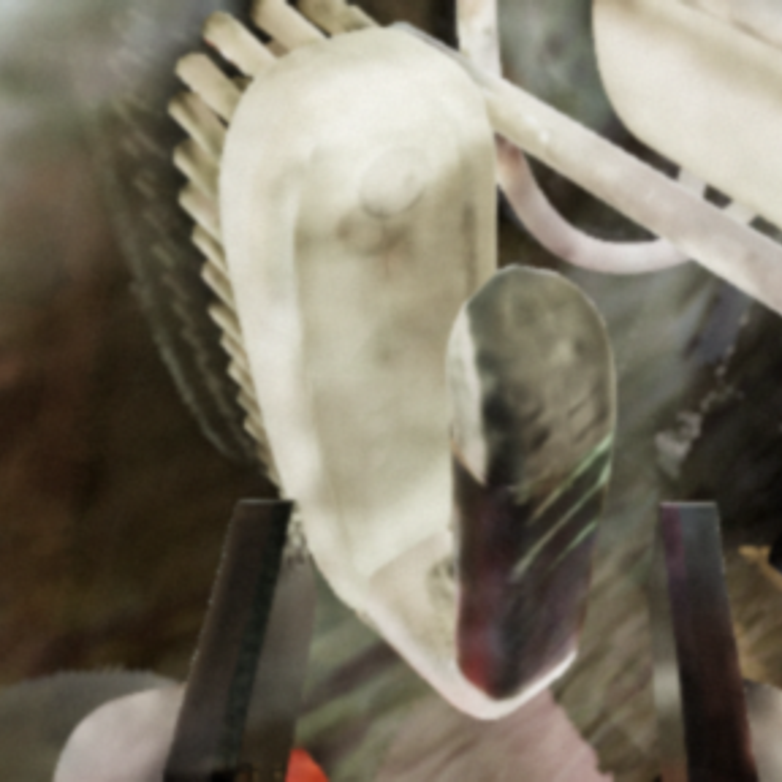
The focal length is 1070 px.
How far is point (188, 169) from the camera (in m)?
0.14
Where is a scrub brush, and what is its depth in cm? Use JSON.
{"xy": [419, 462], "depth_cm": 17.3}
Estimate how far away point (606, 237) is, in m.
0.21
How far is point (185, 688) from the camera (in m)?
0.11
